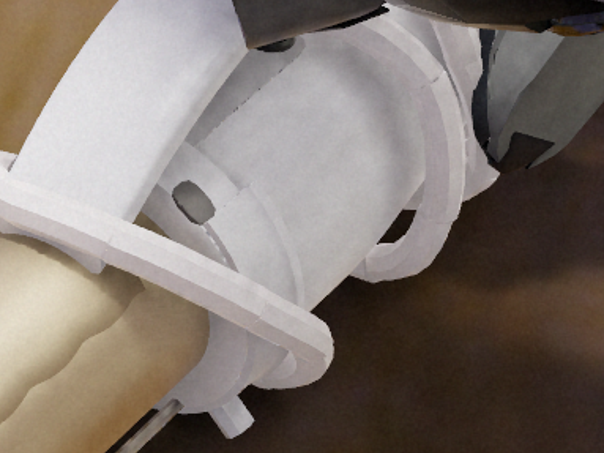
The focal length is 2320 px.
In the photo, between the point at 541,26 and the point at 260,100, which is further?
the point at 260,100

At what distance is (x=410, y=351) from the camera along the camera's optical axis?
279mm

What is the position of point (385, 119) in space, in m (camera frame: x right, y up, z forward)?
(0.010, 0.012, 0.266)

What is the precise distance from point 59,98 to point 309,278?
1.39 inches

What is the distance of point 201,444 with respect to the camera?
0.266 m

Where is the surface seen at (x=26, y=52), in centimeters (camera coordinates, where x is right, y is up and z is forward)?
(-3.9, 2.5, 33.1)

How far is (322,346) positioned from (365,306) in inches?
1.36

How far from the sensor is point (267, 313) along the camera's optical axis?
0.242 m

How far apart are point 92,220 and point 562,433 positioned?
6.5 centimetres

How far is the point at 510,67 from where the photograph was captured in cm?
27.3

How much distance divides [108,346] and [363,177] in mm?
40

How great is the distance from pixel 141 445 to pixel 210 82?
0.042 metres

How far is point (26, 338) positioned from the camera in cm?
23.1

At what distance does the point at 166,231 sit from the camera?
0.807 ft

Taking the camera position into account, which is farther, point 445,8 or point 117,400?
point 117,400

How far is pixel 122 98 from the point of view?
0.242 m

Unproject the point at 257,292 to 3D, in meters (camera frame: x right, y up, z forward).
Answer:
(-0.005, -0.007, 0.241)

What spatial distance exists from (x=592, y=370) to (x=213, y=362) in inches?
1.97

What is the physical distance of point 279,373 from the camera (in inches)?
10.51

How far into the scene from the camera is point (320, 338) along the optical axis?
0.823 feet
